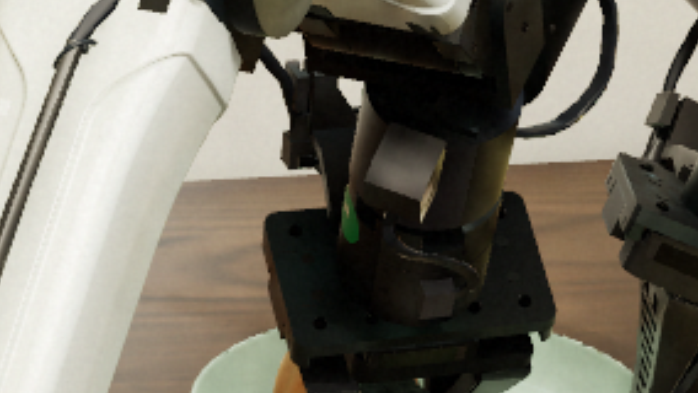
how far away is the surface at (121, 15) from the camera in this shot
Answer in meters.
1.32m.
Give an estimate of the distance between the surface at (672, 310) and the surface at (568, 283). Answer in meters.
0.23m.
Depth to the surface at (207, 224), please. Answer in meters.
2.02m.
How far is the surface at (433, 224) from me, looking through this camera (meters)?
1.65m.
